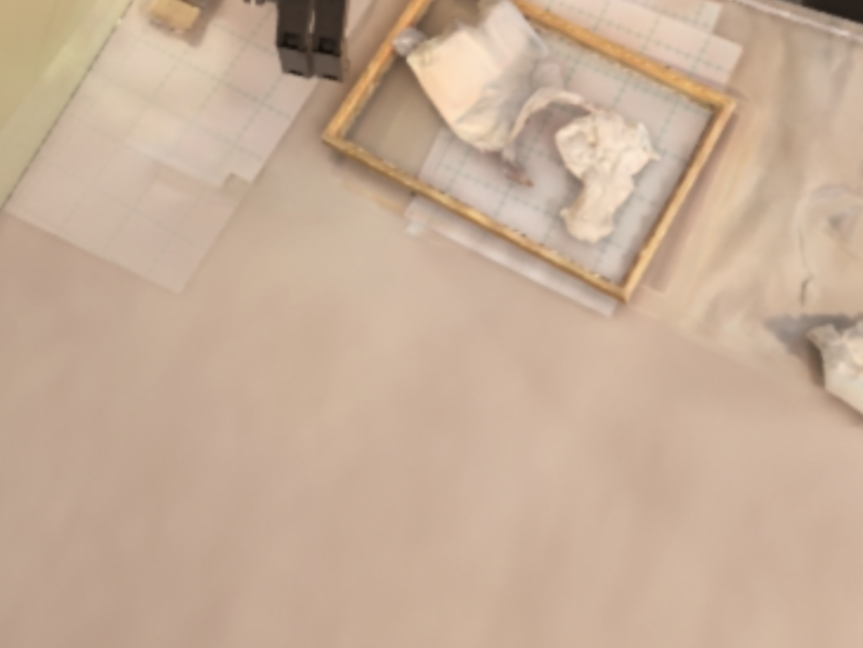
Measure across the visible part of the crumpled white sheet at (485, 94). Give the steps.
Physical span ≈ 11.8 cm
Edge pixels: (447, 122), (548, 48)
Apparent span = √((548 − 447)² + (122 − 48)²) = 125 px
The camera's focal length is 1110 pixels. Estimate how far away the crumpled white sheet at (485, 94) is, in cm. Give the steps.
Depth = focal length × physical span ÷ apparent span = 1110 × 11.8 ÷ 125 = 104.8 cm
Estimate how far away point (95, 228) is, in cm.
103.3
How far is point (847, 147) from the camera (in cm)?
99.0
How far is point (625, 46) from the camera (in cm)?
104.6
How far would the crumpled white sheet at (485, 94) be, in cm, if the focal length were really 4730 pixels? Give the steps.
Depth = focal length × physical span ÷ apparent span = 4730 × 11.8 ÷ 125 = 446.5 cm
